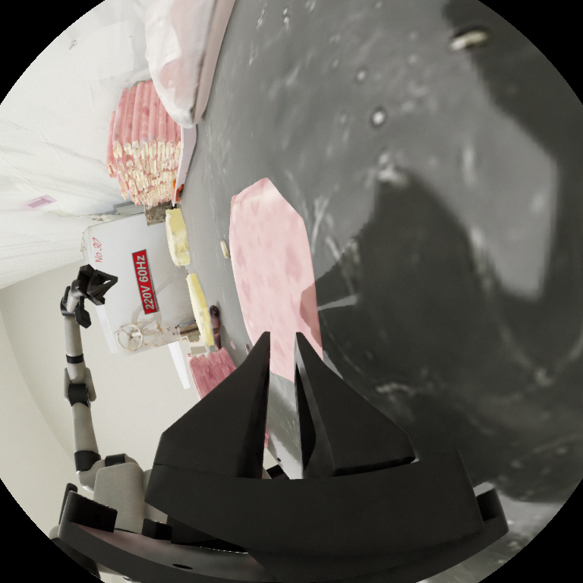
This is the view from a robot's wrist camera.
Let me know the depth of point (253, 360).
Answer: 0.080 meters
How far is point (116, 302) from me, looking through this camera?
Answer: 0.778 meters
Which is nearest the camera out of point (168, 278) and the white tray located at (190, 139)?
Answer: The white tray located at (190, 139)
